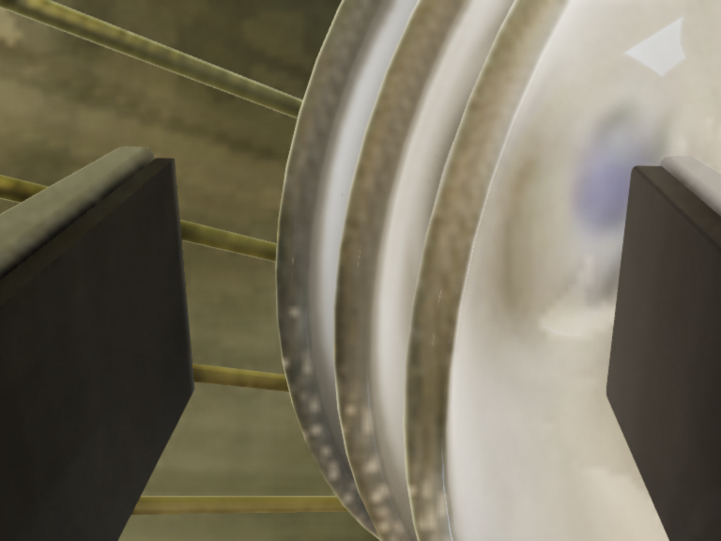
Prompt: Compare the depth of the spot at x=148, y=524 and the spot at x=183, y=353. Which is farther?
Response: spot at x=148, y=524

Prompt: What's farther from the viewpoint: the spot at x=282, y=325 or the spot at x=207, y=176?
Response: spot at x=207, y=176

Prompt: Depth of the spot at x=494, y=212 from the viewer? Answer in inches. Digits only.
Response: 3.7

